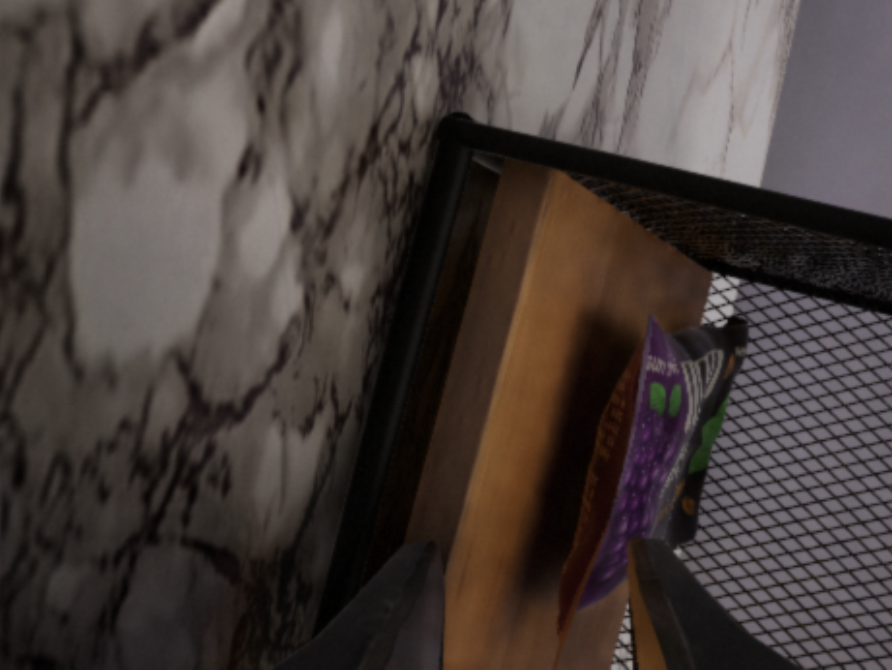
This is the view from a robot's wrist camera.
Operator: Give me the side offset to the purple snack packet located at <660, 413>, measured from the fingertips.
Robot: It comes to 2.3 centimeters to the right.
Operator: which way to nudge the arm for point <745, 465>, left or right
Robot: Right, I think.
Operator: Right or left: which way to slide the gripper toward point <393, 95>?
Robot: Pretty sure it's left.
Operator: gripper pushed 2 centimeters where it points... still short of the shelf located at <542, 268>? Answer yes or no.
Robot: yes
Operator: Please estimate how far the purple snack packet lies ahead of the gripper tips along its pointing axis.
Robot: 4.5 centimeters in the pointing direction.
